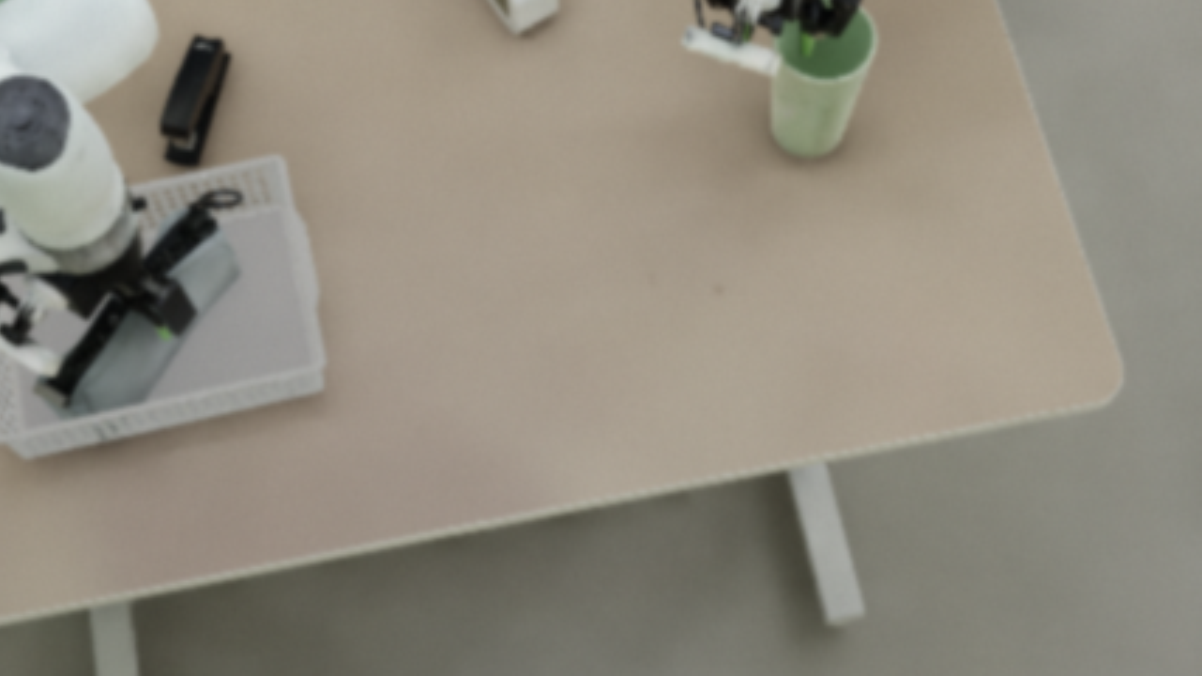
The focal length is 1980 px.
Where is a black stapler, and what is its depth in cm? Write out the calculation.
Pixel: (209, 74)
Endpoints: (173, 163), (210, 39)
Size in pixels = √((210 - 173)² + (163 - 39)²) = 129 px
Real size ≈ 12.1 cm
Depth = focal length × real size / size in pixels = 1980 × 12.1 / 129 = 185.7 cm
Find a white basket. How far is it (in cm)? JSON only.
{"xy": [257, 367], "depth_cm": 174.9}
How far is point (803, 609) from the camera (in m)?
2.533
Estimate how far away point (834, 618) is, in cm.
245.8
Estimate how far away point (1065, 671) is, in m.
2.482
